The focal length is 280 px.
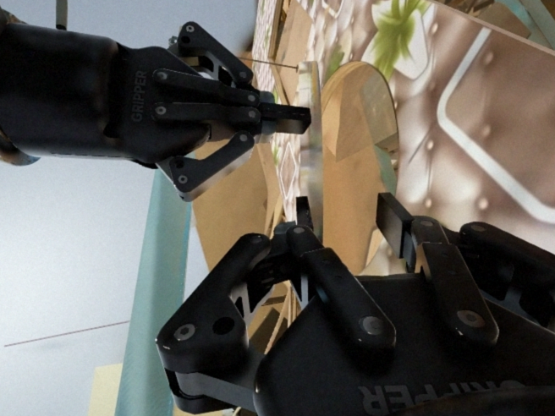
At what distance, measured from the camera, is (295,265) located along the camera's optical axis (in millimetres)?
122

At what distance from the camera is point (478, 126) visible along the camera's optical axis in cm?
15.5

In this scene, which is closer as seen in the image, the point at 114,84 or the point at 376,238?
the point at 114,84

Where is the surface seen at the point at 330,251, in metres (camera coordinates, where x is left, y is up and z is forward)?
(-0.019, -0.015, 0.100)

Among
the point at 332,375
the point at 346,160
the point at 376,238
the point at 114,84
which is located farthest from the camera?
the point at 346,160

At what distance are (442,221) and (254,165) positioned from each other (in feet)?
5.331

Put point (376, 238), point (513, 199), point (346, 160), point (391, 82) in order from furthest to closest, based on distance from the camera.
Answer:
1. point (346, 160)
2. point (376, 238)
3. point (391, 82)
4. point (513, 199)

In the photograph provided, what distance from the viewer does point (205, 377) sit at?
76mm

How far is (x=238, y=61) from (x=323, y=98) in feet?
0.747

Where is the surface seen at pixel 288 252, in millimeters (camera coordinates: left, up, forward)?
(-5, -18, 119)

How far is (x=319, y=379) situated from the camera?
6.6 cm

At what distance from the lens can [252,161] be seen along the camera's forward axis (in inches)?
69.62

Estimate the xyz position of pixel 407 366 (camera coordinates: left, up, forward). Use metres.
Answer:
(-0.031, -0.037, 0.067)

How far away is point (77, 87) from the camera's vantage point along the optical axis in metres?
0.146

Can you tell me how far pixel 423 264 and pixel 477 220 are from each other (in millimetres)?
88

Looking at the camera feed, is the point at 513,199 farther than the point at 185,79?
No

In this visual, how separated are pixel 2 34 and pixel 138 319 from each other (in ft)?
0.818

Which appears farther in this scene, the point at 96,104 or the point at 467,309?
the point at 96,104

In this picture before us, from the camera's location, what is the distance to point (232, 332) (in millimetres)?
76

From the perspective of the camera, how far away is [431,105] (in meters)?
0.188

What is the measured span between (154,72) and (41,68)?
0.182 ft

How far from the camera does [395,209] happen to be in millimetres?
140

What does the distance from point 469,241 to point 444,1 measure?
161.0cm
